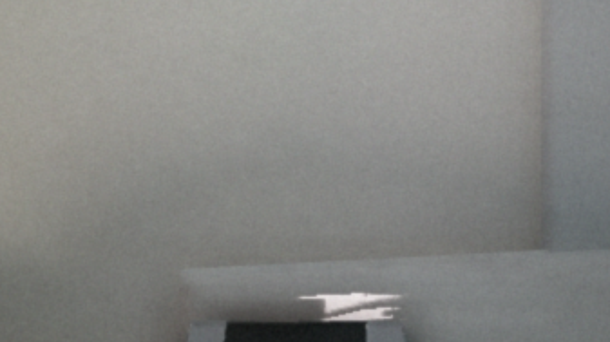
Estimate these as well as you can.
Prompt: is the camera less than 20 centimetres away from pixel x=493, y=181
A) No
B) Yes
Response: B) Yes

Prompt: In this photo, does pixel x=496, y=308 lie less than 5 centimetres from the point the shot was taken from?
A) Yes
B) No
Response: B) No

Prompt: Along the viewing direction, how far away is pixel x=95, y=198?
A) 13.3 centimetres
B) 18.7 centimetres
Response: A) 13.3 centimetres

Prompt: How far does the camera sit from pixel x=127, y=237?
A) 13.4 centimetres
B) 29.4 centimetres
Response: A) 13.4 centimetres

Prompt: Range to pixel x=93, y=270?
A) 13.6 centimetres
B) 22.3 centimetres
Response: A) 13.6 centimetres

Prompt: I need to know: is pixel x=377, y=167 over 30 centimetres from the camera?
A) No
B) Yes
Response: A) No

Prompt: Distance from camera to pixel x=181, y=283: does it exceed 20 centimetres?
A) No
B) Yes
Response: A) No

